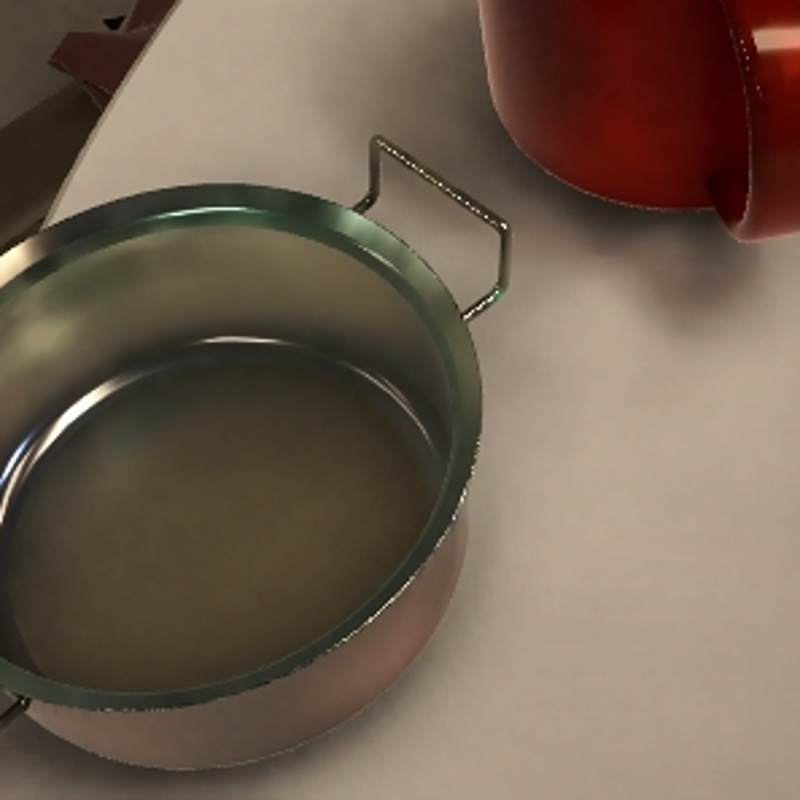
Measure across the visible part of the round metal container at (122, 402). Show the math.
True span ≈ 10.0 cm
Edge pixels: (108, 759), (203, 183)
Span in the image = sqrt((203 - 108)^2 + (759 - 183)^2) = 584 px
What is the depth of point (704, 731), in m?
0.250
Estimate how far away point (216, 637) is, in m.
0.274
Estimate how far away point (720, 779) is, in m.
0.245
